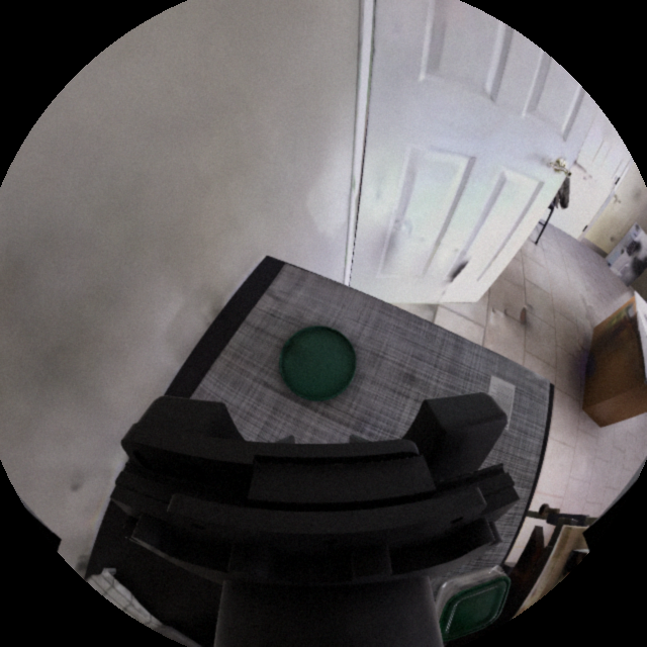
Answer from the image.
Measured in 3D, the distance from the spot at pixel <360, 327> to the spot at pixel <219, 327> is 181 millimetres.
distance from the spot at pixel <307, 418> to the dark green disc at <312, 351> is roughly 76 millimetres
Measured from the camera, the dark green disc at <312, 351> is 275 millimetres away.
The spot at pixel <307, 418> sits 242 millimetres from the camera.
